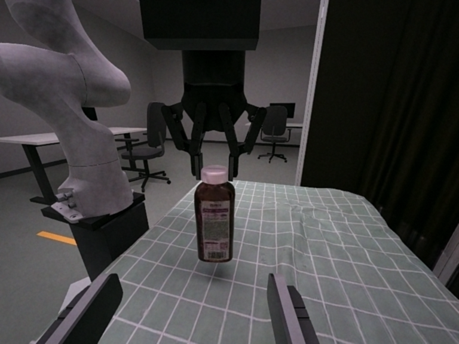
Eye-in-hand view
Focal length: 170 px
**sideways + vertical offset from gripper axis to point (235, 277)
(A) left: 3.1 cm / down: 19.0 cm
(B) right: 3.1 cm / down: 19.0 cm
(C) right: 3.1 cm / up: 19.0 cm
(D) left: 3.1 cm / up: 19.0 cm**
(B)

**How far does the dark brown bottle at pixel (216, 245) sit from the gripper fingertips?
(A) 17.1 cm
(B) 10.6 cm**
(A)

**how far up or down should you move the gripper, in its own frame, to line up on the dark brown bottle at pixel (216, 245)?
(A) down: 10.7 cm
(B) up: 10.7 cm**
(A)

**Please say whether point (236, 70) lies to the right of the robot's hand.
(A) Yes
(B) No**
(A)

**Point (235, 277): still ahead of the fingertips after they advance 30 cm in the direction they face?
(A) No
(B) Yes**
(A)

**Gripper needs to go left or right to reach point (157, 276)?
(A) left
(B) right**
(A)

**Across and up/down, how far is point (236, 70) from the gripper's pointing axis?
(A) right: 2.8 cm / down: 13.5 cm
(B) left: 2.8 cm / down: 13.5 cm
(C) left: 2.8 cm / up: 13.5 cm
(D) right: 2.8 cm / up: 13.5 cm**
(D)

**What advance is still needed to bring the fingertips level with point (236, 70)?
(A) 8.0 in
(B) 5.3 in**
(B)

